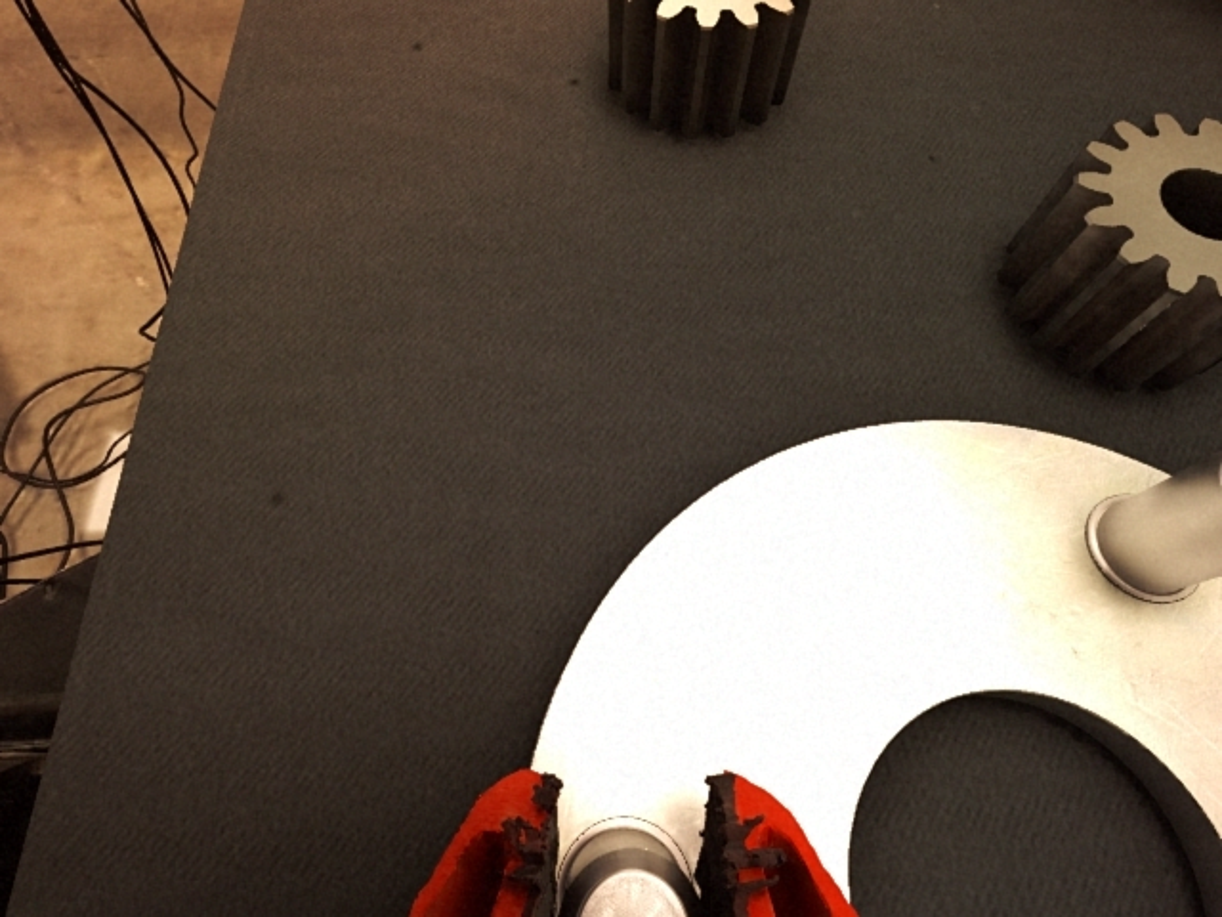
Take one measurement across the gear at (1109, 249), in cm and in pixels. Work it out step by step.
True span ≈ 4.4 cm
Opposite edges: (1109, 128), (1109, 380)
Span in pixels = 380 − 128 = 252 px
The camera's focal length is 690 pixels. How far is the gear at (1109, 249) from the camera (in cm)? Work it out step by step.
Depth = focal length × true span ÷ span in pixels = 690 × 4.4 ÷ 252 = 12.0 cm
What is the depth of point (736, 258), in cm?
14.0
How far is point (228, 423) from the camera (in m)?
0.124
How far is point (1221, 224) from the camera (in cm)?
11.9
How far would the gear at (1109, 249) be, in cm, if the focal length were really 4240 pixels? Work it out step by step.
Depth = focal length × true span ÷ span in pixels = 4240 × 4.4 ÷ 252 = 74.0 cm
